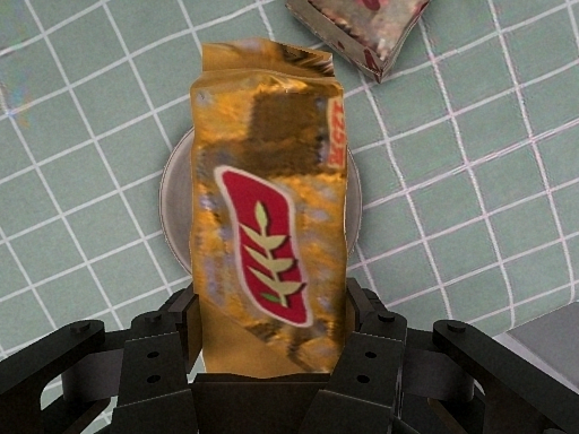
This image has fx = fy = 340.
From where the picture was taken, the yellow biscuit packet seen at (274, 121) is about one hundred seventeen millimetres away.
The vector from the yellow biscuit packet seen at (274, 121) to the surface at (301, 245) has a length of forty-six millimetres.
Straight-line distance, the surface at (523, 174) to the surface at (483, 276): seventy-nine millimetres.
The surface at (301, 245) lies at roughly one hundred twenty-three millimetres from the camera.
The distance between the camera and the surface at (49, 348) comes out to eighty-five millimetres.
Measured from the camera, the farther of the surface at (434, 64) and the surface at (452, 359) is the surface at (434, 64).
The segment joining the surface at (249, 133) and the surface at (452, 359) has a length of ninety-two millimetres.
